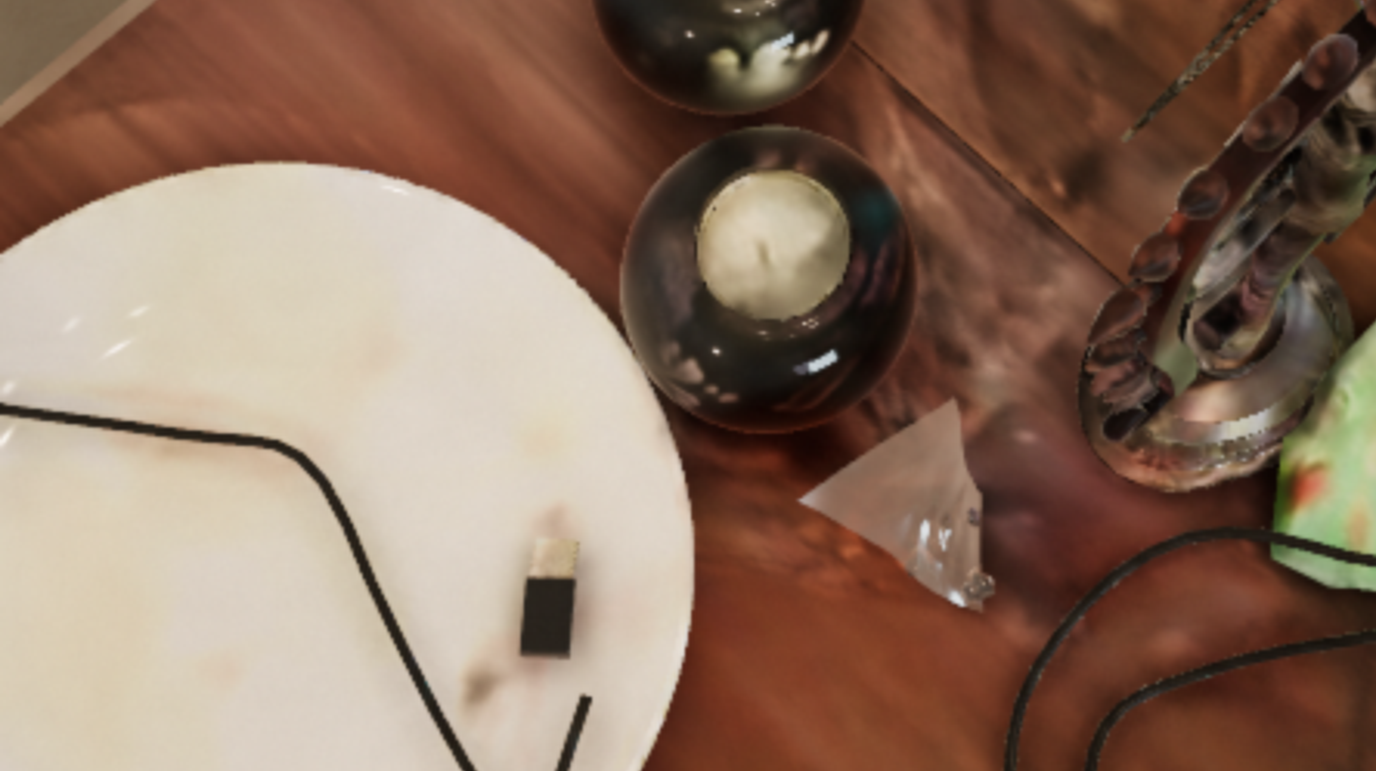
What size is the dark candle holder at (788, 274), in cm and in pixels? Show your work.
Physical span ≈ 7.9 cm
Opposite edges: (770, 127), (770, 432)
Span in the image = 432 - 127 = 305 px
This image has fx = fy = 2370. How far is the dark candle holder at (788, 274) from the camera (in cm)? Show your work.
Distance = focal length * physical span / span in the image = 2370 * 7.9 / 305 = 61.4 cm
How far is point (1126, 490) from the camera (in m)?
0.644
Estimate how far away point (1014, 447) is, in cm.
64.7
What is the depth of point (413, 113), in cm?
67.1
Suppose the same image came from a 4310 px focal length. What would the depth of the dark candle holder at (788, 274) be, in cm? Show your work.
Distance = focal length * physical span / span in the image = 4310 * 7.9 / 305 = 111.6 cm
